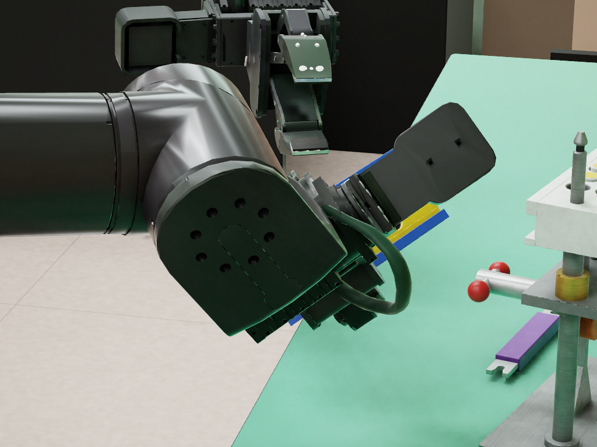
- How far do you reckon point (x=492, y=341) is from the cylindrical handle @ (x=497, y=275) (feet)?
- Roughly 0.5 ft in a straight line.
- The cylindrical handle @ (x=497, y=275) — depth (feet)?
- Roughly 4.5 ft.
- 2 ft: is the blue tray @ (x=436, y=220) farther than that from the camera? (Y/N)
- Y
- Is it point (x=492, y=341) or point (x=562, y=109) that's closer to the camera?
- The closer one is point (x=492, y=341).
- Say whether the purple bar @ (x=516, y=359) is located less than 3.2 ft from the camera that shot this. (Y/N)
- N
- Measure the straight-line distance from the blue tray @ (x=436, y=220) to the purple bar @ (x=516, y=359). Give it in feet.
- About 0.6 ft, straight-line.
- Which would the camera see as farther away: point (x=487, y=375) or point (x=121, y=223)?
- Point (x=487, y=375) is more distant.
